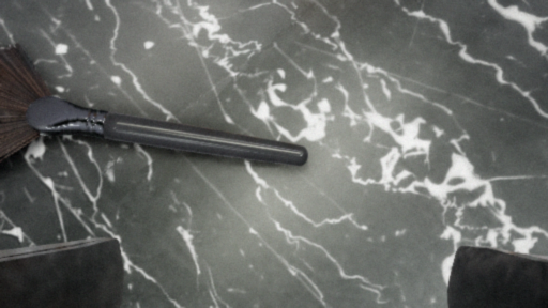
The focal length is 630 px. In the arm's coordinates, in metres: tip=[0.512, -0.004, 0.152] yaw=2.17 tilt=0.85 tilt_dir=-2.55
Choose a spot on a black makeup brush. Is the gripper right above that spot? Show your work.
Black makeup brush: pixel (30, 114)
Spot straight below the gripper: (273, 265)
Offset right in the image ≈ -0.131 m
Offset up in the image ≈ 0.078 m
Image right, in the arm's axes = (cos(yaw), sin(yaw)) = (cos(2.17), sin(2.17)) = (-0.564, 0.826)
Image up, in the arm's axes = (-sin(yaw), cos(yaw)) = (-0.826, -0.564)
Move = offset right × image right + offset up × image up = -0.131 × (-0.564, 0.826) + 0.078 × (-0.826, -0.564) = (0.009, -0.152) m
New position = tip + move = (0.512, -0.004) + (0.009, -0.152) = (0.521, -0.156) m
Length of the move = √(0.009² + (-0.152)²) = 0.152 m
Lined up (within 0.02 m)? 0.152 ≥ 0.02, so no
